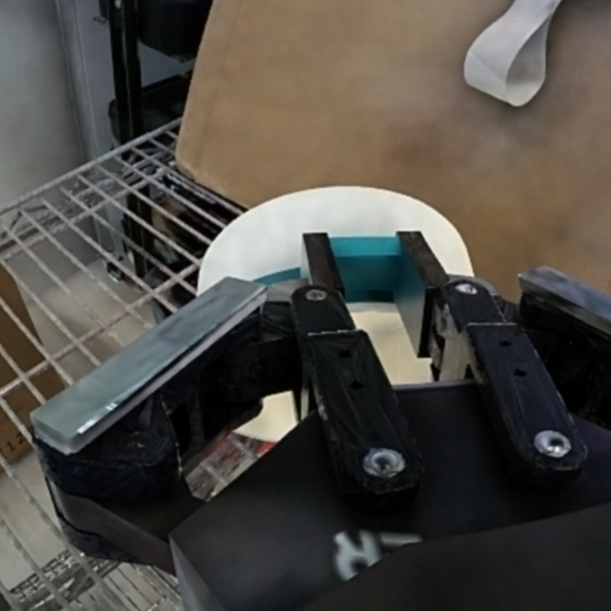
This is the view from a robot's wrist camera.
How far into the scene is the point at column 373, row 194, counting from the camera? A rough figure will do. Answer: about 21 centimeters
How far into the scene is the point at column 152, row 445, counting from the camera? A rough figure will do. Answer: about 8 centimeters
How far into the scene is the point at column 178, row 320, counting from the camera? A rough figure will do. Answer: about 11 centimeters
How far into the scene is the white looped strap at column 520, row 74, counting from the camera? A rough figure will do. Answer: about 30 centimeters
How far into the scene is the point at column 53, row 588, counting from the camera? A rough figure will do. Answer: about 23 centimeters
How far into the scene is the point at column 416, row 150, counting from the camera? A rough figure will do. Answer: about 35 centimeters
